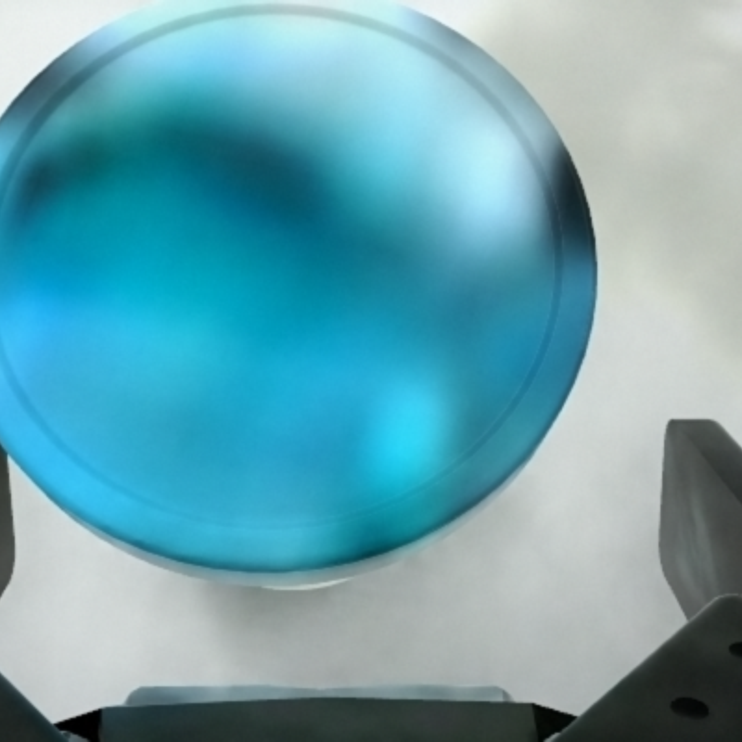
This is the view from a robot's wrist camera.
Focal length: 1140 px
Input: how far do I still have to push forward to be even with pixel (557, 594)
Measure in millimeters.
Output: 18 millimeters or so.
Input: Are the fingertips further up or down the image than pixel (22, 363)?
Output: The fingertips are further down in the image.
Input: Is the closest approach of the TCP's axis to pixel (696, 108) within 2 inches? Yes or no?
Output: no
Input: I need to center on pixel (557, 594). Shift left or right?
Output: Right, that's it.
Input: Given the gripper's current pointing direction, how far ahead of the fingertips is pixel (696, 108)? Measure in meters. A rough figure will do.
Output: Estimated 0.08 meters.
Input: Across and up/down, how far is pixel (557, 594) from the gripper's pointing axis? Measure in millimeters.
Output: Go 36 millimeters to the right and 33 millimeters down.
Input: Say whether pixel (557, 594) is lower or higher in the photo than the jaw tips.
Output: Pixel (557, 594) is lower in the photo.
